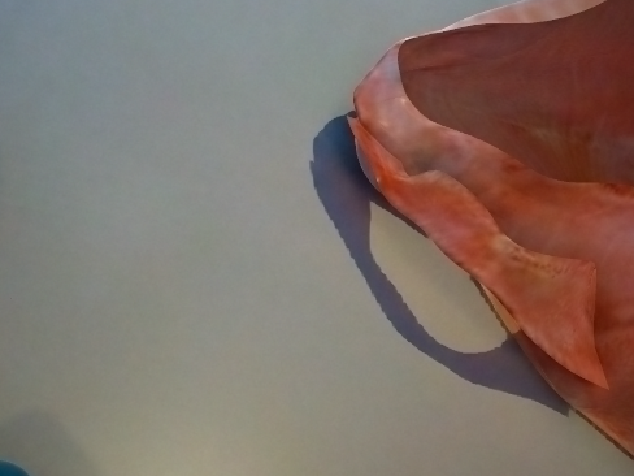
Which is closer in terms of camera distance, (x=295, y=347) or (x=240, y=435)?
(x=240, y=435)

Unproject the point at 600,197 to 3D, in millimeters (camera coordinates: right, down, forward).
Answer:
(97, -15, 254)

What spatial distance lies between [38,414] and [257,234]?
94mm

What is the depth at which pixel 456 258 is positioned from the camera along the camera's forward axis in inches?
8.96

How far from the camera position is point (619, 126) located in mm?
354

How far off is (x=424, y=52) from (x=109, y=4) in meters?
0.132

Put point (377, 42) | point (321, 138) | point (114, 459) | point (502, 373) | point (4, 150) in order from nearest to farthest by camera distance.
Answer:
point (114, 459)
point (4, 150)
point (502, 373)
point (321, 138)
point (377, 42)

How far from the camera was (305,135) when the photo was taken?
0.282 metres

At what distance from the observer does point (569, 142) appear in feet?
1.149

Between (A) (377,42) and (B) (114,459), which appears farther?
(A) (377,42)

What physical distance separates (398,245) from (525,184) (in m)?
0.050

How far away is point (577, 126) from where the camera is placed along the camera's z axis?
0.353 metres

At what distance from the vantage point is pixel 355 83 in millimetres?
313

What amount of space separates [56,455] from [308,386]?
7.6 centimetres

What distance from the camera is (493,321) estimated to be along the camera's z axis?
26.6cm

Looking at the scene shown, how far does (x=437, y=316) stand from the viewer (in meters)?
0.257

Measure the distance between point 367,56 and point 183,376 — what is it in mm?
186

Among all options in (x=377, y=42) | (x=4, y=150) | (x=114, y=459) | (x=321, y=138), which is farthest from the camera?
(x=377, y=42)

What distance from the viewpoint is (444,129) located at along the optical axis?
0.258 metres

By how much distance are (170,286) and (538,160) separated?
0.632ft

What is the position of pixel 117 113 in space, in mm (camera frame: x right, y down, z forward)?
(-72, -45, 248)

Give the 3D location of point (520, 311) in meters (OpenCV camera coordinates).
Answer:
(0.062, 0.022, 0.228)

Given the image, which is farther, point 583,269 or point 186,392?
point 583,269
